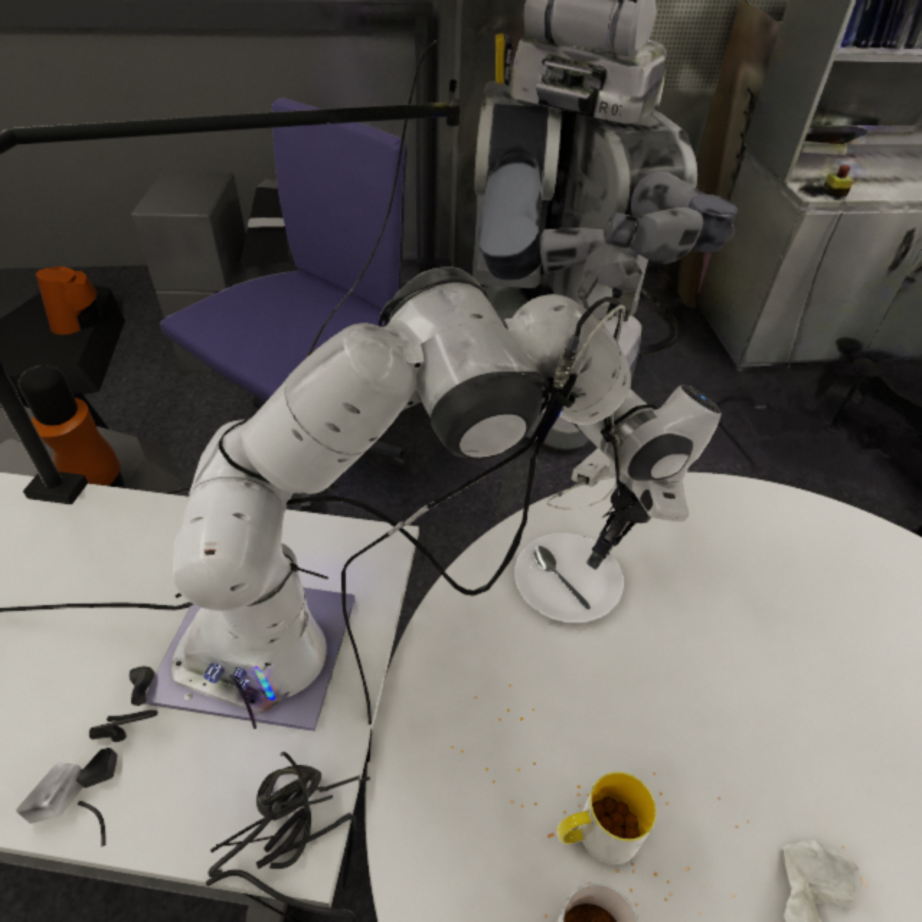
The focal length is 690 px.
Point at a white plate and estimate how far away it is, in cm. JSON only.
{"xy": [530, 584], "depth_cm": 120.4}
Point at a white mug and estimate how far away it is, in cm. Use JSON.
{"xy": [608, 850], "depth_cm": 86.4}
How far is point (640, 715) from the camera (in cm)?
104.4
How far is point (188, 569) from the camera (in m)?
0.71
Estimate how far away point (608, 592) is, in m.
1.19
